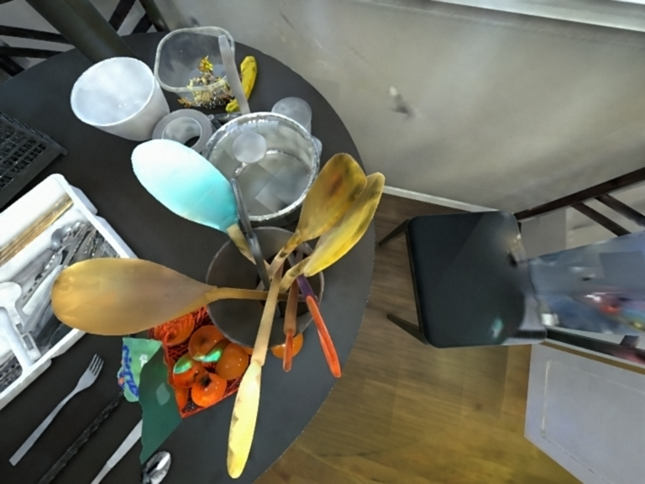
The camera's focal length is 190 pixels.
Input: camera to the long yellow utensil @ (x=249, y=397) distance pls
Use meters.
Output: 0.150
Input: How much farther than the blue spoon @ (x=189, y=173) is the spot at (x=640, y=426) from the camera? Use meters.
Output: 0.438
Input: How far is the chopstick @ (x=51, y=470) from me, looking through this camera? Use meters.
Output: 0.310
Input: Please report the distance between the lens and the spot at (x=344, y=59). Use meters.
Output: 0.552
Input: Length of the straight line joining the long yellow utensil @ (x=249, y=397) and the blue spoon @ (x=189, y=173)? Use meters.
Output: 0.177
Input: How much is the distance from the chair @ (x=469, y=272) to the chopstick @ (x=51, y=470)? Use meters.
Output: 1.011
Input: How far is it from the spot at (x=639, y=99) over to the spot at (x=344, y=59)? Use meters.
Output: 0.747
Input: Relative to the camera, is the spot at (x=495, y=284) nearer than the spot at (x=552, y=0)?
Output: No.
